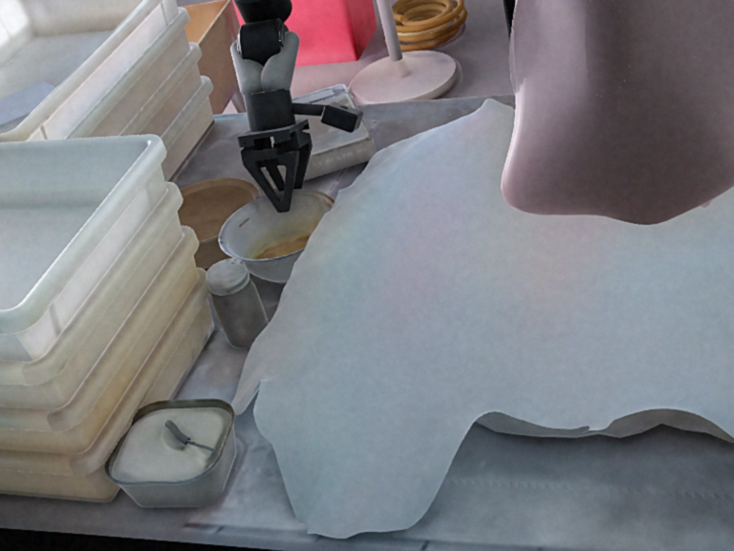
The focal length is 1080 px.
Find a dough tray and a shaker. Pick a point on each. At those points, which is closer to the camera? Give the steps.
Dough tray: at (118, 296), depth ≈ 106.3 cm
Shaker: at (241, 329), depth ≈ 120.0 cm
Depths: 106.3 < 120.0
Closer to the camera: dough tray
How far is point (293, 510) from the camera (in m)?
0.995
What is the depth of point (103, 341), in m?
1.044
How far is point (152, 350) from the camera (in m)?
1.124
